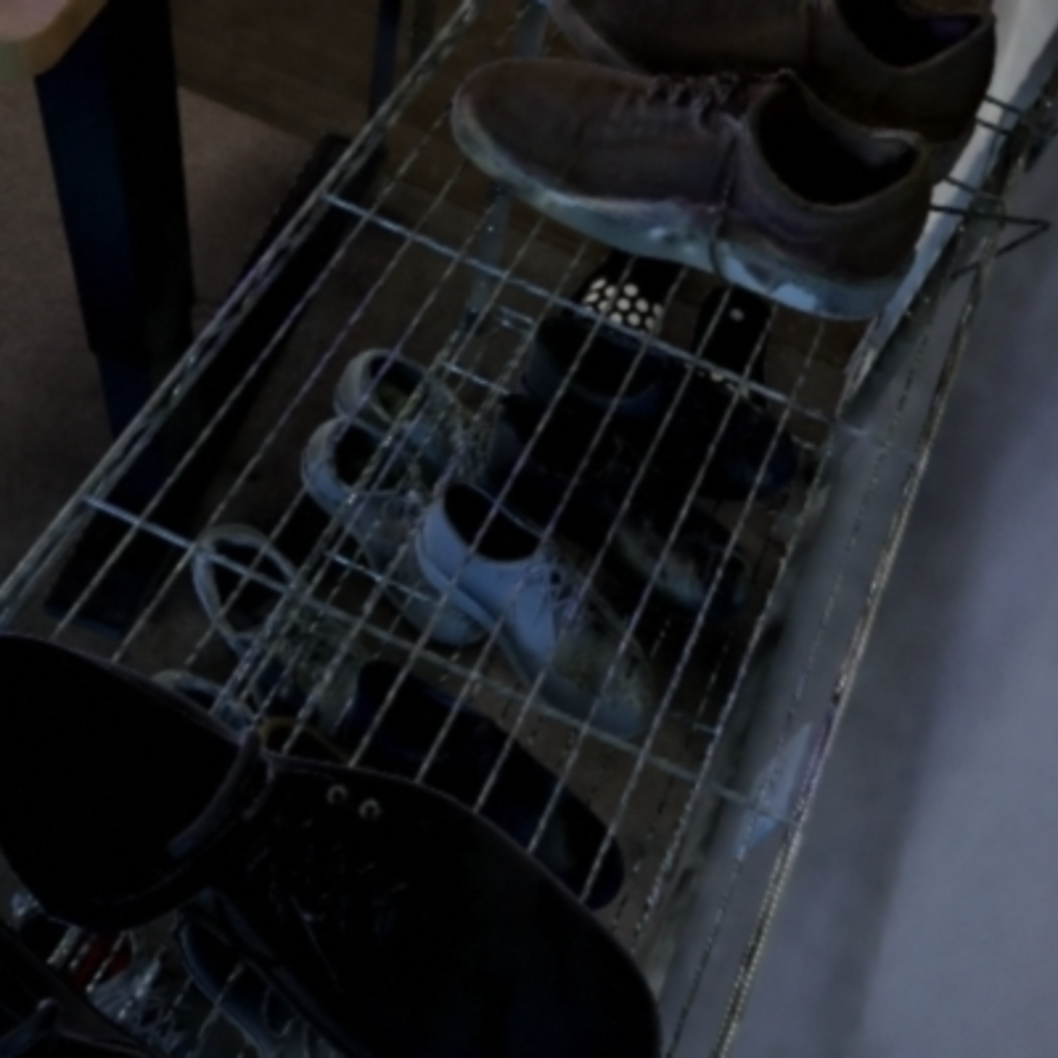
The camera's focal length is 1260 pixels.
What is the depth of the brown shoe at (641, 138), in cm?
72.8
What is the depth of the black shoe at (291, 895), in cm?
50.5
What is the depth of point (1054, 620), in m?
0.56
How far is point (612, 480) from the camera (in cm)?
108.5
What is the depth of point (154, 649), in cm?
119.6
